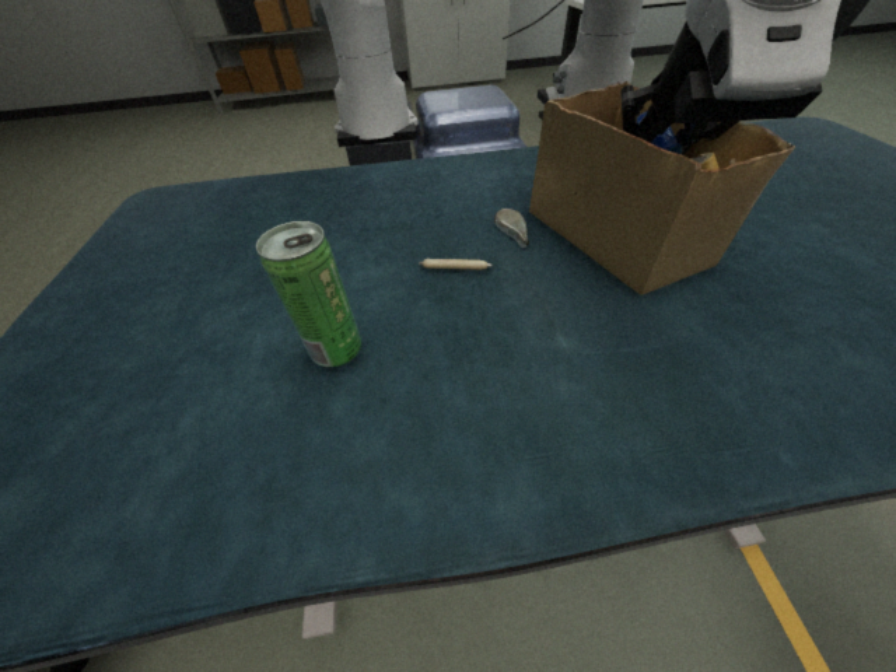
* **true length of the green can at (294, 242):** 0.15m
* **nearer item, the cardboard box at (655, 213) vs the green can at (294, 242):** the green can
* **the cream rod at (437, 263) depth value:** 0.49m
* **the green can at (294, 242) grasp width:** 0.05m
